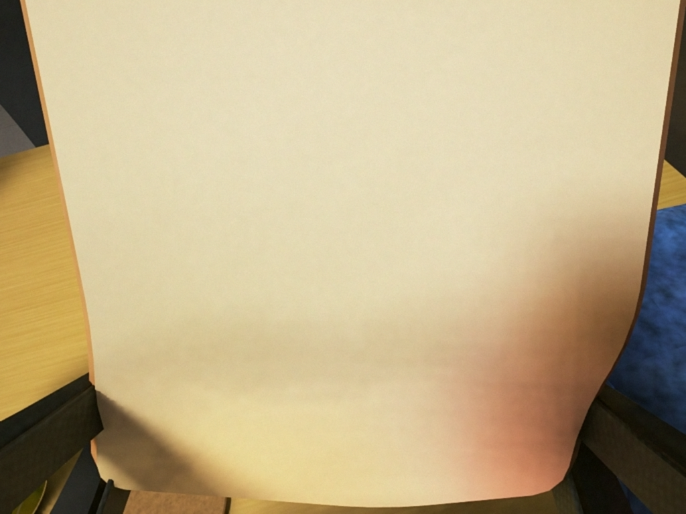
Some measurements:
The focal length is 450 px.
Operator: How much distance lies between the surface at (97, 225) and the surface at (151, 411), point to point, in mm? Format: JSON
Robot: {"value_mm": 35}
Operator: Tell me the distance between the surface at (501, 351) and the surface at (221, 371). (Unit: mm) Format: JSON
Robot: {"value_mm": 49}
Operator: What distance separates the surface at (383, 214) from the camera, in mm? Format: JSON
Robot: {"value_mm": 71}
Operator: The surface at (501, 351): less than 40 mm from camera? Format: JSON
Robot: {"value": false}
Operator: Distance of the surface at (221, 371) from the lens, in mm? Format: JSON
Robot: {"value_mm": 79}
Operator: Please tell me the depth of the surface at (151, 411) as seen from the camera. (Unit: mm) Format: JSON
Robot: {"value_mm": 81}
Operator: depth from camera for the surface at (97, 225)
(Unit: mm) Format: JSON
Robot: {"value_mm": 73}
